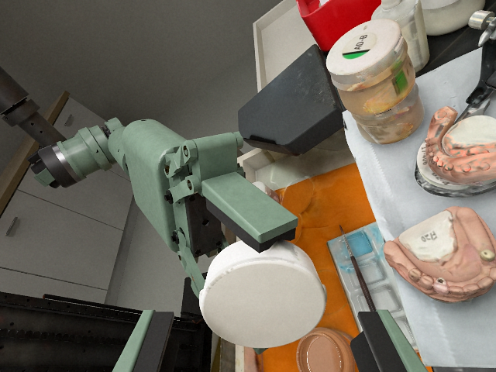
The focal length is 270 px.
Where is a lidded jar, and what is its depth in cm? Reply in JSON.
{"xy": [373, 102], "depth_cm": 22.8}
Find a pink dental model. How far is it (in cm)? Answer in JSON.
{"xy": [447, 246], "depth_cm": 18.7}
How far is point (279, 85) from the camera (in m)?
0.503
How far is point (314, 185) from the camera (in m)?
0.525
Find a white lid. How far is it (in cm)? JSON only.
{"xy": [291, 283], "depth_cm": 11.7}
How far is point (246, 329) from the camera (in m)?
0.130
